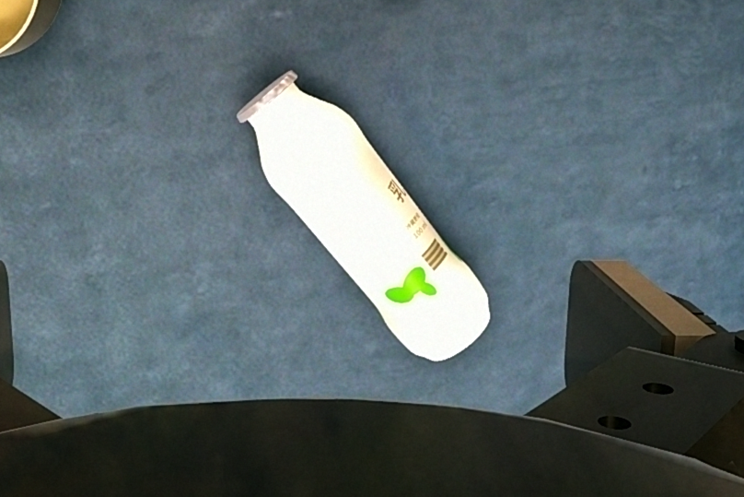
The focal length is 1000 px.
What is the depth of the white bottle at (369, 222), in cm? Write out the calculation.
True size: about 3.5 cm
Opposite edges: (331, 254), (406, 192)
Size in pixels = sqrt((406 - 331)^2 + (254 - 192)^2) = 97 px
Depth = focal length * true size / size in pixels = 1000 * 3.5 / 97 = 36.1 cm
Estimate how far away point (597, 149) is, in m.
0.386
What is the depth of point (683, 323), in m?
0.119
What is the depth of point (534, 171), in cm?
38.8
